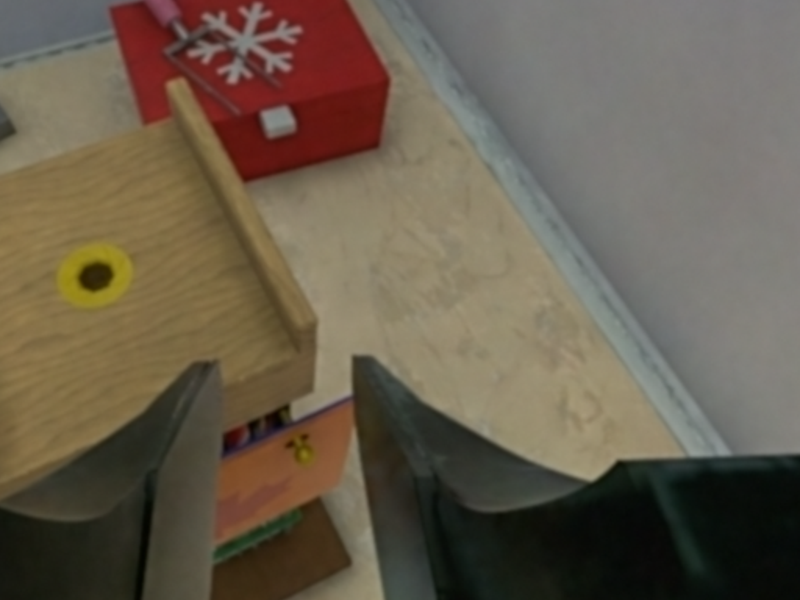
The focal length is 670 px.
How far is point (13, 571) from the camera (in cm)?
4.6
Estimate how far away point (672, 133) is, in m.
0.506
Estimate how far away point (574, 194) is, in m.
0.641
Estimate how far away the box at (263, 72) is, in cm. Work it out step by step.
True span ≈ 22.5 cm
Endpoints: (135, 105), (373, 45)
Apparent span = √((373 - 135)² + (105 - 45)²) = 245 px
Distance = focal length · true span / apparent span = 670 · 22.5 / 245 = 61.5 cm
